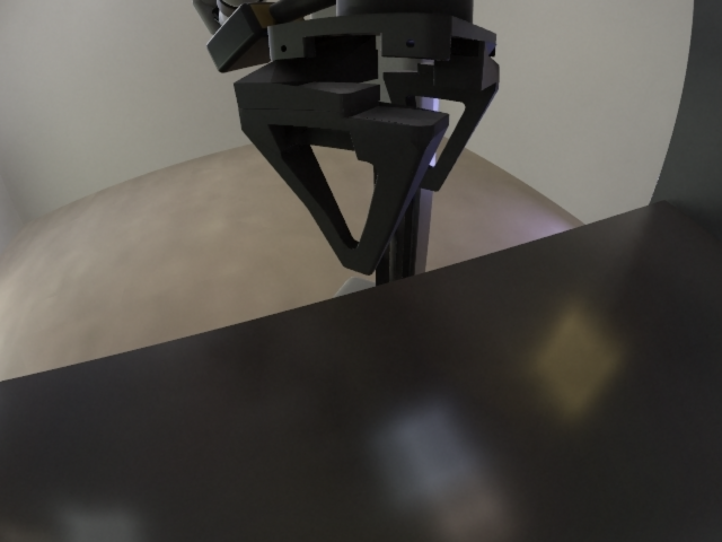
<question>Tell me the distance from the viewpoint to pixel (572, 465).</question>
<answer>The camera sees pixel (572, 465) at a depth of 13.6cm.</answer>
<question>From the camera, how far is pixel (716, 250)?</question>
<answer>The camera's distance to pixel (716, 250) comes out to 27.5cm.</answer>
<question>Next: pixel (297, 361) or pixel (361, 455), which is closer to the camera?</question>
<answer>Looking at pixel (297, 361) and pixel (361, 455), the camera sits closer to pixel (361, 455).</answer>
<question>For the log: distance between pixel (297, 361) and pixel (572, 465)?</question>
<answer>Taking depth into account, pixel (297, 361) and pixel (572, 465) are 18.2cm apart.</answer>
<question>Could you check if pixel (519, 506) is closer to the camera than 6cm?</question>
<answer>no</answer>
